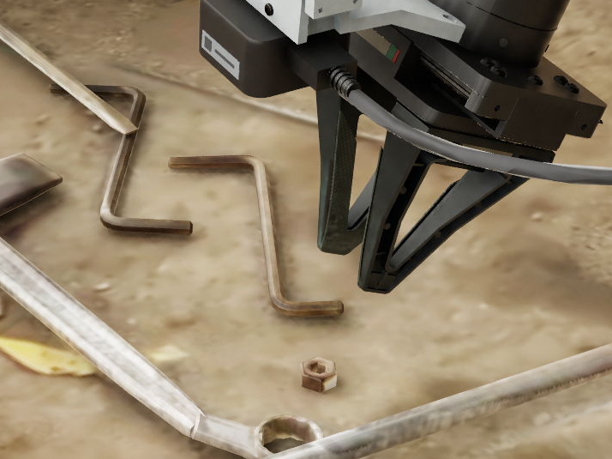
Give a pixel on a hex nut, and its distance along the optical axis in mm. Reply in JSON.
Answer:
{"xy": [322, 373], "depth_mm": 1045}

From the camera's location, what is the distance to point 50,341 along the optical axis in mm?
1062

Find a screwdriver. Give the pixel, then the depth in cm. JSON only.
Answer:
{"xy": [45, 63], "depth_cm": 120.3}

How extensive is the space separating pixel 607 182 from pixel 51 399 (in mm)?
260

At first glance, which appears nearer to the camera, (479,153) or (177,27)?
(479,153)

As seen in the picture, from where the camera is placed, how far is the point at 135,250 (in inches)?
43.84

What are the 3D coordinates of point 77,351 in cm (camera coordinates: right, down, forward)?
(-8.5, 4.5, 103.3)

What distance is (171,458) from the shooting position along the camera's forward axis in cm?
101.1

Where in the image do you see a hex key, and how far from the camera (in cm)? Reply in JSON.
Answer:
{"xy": [260, 183], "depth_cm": 114.7}

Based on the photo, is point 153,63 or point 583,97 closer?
point 583,97

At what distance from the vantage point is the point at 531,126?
971 mm

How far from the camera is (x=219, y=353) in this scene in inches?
41.84

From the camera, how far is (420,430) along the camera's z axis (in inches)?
39.39

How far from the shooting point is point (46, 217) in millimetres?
1129

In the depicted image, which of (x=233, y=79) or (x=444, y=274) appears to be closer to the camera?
(x=233, y=79)

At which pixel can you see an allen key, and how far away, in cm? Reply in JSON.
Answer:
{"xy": [109, 196], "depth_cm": 113.2}

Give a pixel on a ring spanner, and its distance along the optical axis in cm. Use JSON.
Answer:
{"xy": [159, 389], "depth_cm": 101.5}

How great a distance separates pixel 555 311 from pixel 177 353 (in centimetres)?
15.2

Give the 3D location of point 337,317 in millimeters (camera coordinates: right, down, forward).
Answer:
(12, 34, 1086)

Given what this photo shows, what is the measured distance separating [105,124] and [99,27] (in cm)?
8.2

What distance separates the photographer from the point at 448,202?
1.02 metres

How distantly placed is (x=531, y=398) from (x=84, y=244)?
203 mm
